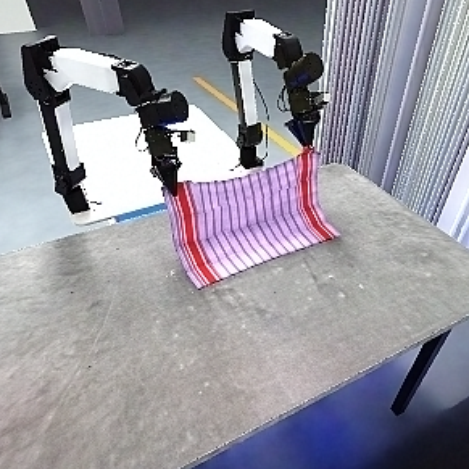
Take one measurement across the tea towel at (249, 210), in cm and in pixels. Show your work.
Actual span: about 24.4 cm
Endpoints: (240, 176), (264, 262)
Apparent span = sqrt((264 - 240)^2 + (262 - 176)^2) = 89 px
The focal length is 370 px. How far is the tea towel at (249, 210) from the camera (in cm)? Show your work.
Depth = focal length * actual span / apparent span = 370 * 24.4 / 89 = 101.4 cm
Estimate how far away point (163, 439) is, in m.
0.665
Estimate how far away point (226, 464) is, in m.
1.351
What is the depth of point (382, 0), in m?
1.766
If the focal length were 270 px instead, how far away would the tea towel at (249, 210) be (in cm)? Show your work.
Depth = focal length * actual span / apparent span = 270 * 24.4 / 89 = 74.0 cm
